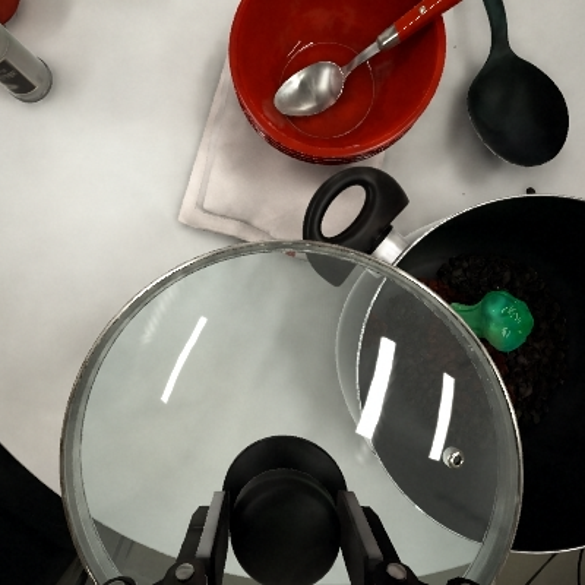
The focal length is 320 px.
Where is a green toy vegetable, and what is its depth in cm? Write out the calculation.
Position in the image: (506, 321)
Opposite edges: (481, 302), (521, 343)
Span in pixels = √((521 − 481)² + (343 − 302)²) = 57 px
Physical span ≈ 4.7 cm
Distance = focal length × physical span ÷ span in pixels = 320 × 4.7 ÷ 57 = 26.4 cm
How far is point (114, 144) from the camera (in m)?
0.317
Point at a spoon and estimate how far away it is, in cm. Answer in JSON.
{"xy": [299, 92], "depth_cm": 29.1}
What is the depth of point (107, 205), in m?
0.317
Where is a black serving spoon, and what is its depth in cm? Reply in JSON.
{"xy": [536, 122], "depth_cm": 29.4}
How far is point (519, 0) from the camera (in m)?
0.313
